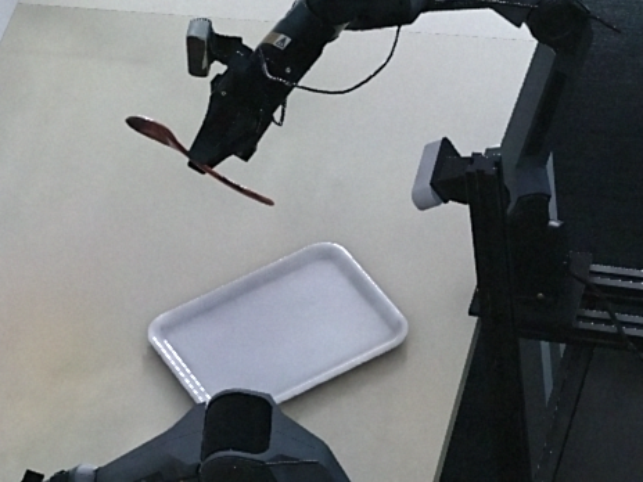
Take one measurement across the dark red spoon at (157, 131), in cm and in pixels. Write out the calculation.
True size ≈ 6.4 cm
Edges: (127, 116), (181, 144)
Size in the image = √((181 - 127)² + (144 - 116)²) = 61 px
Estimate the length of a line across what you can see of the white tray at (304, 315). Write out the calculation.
True size ≈ 25.9 cm
Edges: (178, 378), (376, 286)
Size in the image = √((376 - 178)² + (378 - 286)²) = 218 px
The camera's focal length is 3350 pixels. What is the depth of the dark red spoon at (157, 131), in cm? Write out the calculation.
Depth = focal length × true size / size in the image = 3350 × 6.4 / 61 = 351.5 cm
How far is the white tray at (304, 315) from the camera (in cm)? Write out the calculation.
Depth = focal length × true size / size in the image = 3350 × 25.9 / 218 = 398.0 cm
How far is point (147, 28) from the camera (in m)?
4.30
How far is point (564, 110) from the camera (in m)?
3.66
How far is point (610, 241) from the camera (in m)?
4.95
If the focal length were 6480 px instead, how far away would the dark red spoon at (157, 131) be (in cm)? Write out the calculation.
Depth = focal length × true size / size in the image = 6480 × 6.4 / 61 = 679.9 cm
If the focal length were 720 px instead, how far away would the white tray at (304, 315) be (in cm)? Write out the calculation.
Depth = focal length × true size / size in the image = 720 × 25.9 / 218 = 85.5 cm
